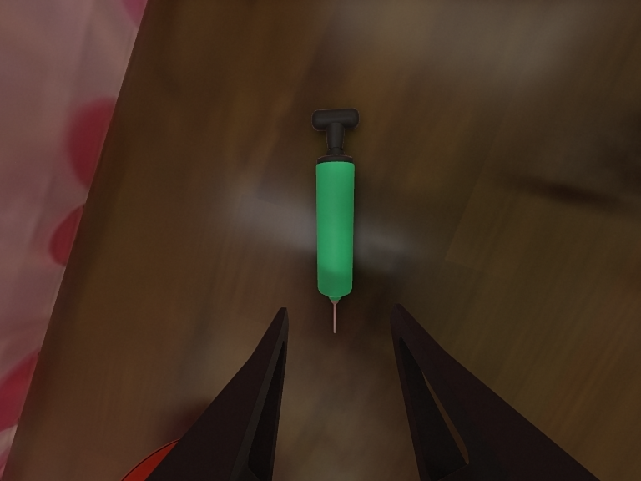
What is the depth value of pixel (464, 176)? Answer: Around 0.184 meters
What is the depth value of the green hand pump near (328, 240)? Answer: Around 0.173 meters
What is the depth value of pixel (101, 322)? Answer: Around 0.241 meters
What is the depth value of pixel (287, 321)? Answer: Around 0.118 meters
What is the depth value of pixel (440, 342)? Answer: Around 0.203 meters
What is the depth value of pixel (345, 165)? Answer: Around 0.166 meters
